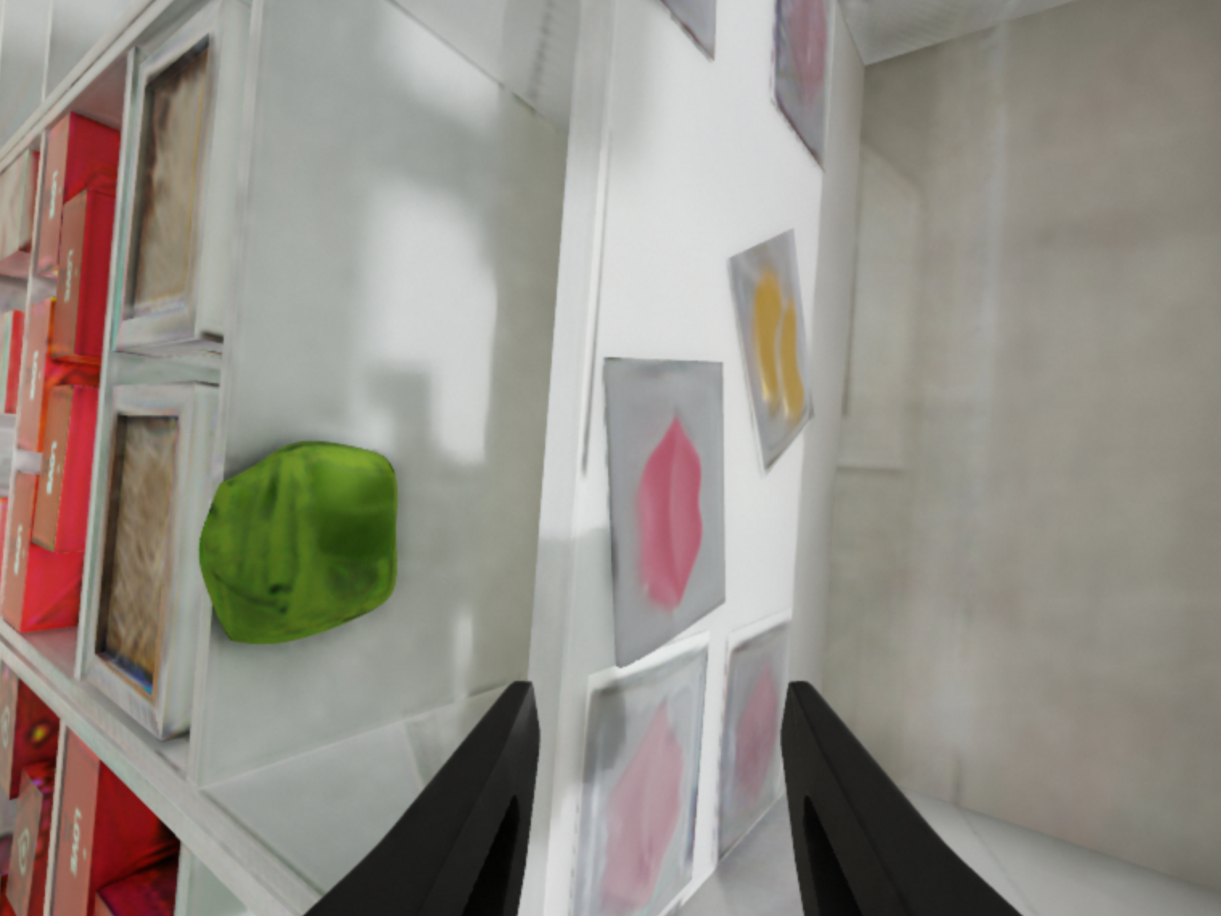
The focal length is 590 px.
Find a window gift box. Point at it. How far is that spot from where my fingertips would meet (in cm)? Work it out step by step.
Where the fingertips would meet: pixel (660, 709), depth ≈ 9.3 cm
Window gift box: pixel (113, 598), depth ≈ 44.5 cm
Forward = object depth - fingertip depth = 44.5 - 9.3 = 35.2 cm
Right of the fingertips ≈ -41.0 cm
Down from the fingertips ≈ 6.0 cm
Distance = √(forward² + right² + down²) = √(35.2² + (-41.0)² + 6.0²) = 54.4 cm
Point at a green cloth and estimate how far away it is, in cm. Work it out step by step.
Location: (296, 565)
Edge pixels: (298, 441), (298, 638)
Apparent size = 638 - 441 = 197 px
True size ≈ 11.3 cm
Depth = focal length × true size / apparent size = 590 × 11.3 / 197 = 33.8 cm
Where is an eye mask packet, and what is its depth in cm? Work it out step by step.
Location: (771, 303)
Edge pixels: (761, 243), (785, 452)
Apparent size = √((785 - 761)² + (452 - 243)²) = 210 px
True size ≈ 10.8 cm
Depth = focal length × true size / apparent size = 590 × 10.8 / 210 = 30.3 cm
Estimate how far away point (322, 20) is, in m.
0.355
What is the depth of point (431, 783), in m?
0.066
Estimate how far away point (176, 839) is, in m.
0.448
